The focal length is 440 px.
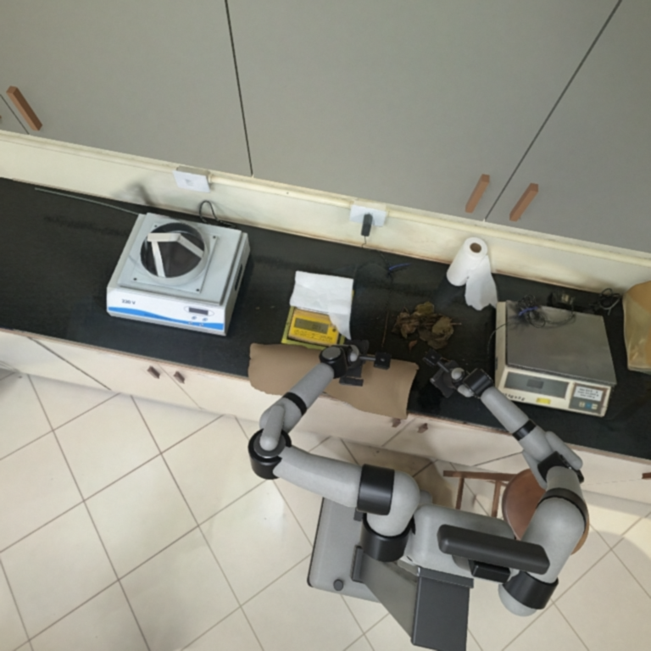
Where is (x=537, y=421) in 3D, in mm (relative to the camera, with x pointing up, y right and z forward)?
(-311, 687, 1436)

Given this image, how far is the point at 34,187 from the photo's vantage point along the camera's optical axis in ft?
5.581

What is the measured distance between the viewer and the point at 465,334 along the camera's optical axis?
1.545 m

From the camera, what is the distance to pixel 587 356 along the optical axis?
4.689 ft

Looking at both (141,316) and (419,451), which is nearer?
(141,316)

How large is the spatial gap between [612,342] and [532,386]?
1.291ft

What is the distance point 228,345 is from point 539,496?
1.188 metres

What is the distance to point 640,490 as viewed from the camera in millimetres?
1922

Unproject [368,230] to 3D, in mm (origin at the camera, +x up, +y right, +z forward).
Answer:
(301, 136, 1413)

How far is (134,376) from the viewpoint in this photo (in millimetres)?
1836

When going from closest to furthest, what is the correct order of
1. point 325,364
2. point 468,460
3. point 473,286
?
point 325,364, point 473,286, point 468,460

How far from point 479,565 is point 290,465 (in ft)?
1.198

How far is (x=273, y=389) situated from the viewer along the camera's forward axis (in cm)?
142.1

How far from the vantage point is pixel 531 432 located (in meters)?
1.119

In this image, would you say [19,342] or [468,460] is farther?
[468,460]

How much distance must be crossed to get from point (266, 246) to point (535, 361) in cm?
100.3

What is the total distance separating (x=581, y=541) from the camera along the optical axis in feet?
4.867
